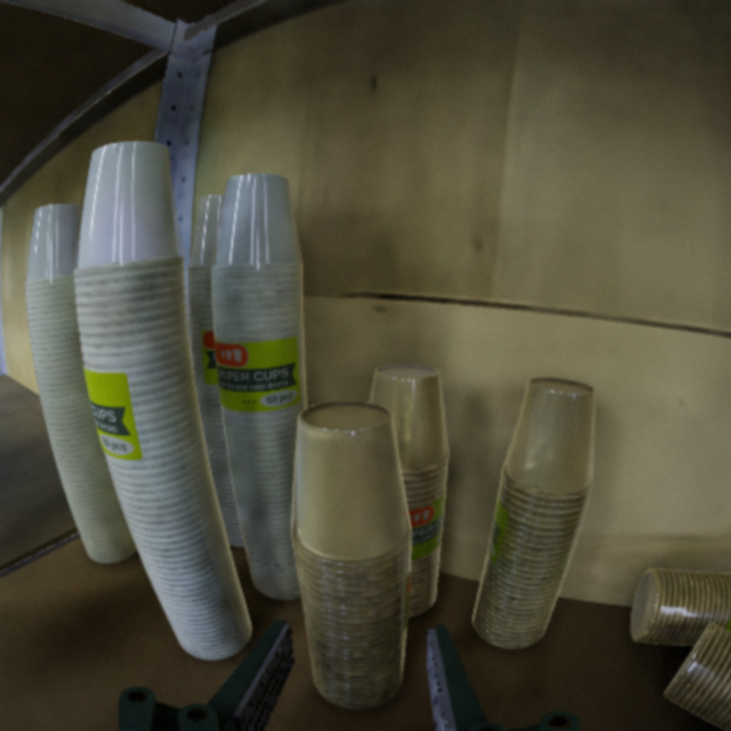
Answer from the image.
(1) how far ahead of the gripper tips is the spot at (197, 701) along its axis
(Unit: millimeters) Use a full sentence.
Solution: For the fingertips to be even with the spot at (197, 701), the arm must advance 13 millimeters.
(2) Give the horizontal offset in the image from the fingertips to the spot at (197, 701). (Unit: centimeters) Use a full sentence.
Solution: Laterally, the spot at (197, 701) lies away from the gripper tips by 9.4 centimeters to the left.
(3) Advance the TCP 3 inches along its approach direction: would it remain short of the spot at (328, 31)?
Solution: Nope.
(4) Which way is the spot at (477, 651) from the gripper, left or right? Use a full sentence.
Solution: The spot at (477, 651) is positioned to the gripper's right.
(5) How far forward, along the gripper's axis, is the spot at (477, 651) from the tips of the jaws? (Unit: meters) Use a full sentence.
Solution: The gripper's remaining advance to be level with the spot at (477, 651) is 0.067 meters.
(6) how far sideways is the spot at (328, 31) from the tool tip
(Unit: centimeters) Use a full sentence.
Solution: The lateral shift required before the jaws line up with the spot at (328, 31) is 3.7 centimeters to the left.
